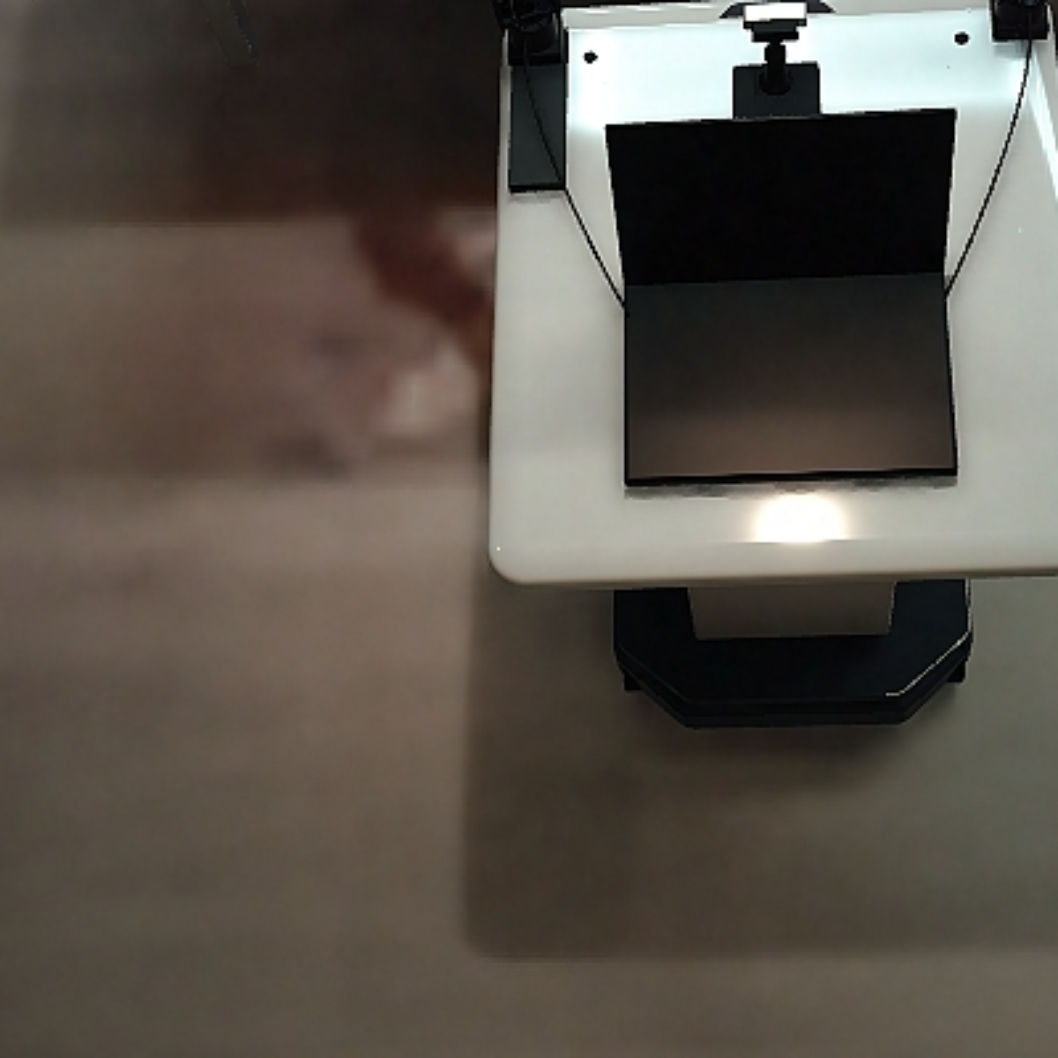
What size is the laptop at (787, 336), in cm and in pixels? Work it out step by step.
Actual size ~ 40.5 cm
Edges: (780, 116), (792, 481)
Size in pixels = sqrt((792 - 780)**2 + (481 - 116)**2) = 365 px
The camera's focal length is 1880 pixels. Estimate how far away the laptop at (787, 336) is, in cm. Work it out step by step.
Distance from the camera = focal length * actual size / size in pixels = 1880 * 40.5 / 365 = 208.6 cm
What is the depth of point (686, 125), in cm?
203.6
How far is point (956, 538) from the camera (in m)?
2.109
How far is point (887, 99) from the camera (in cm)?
233.4
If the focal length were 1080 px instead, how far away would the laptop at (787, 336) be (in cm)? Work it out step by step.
Distance from the camera = focal length * actual size / size in pixels = 1080 * 40.5 / 365 = 119.8 cm
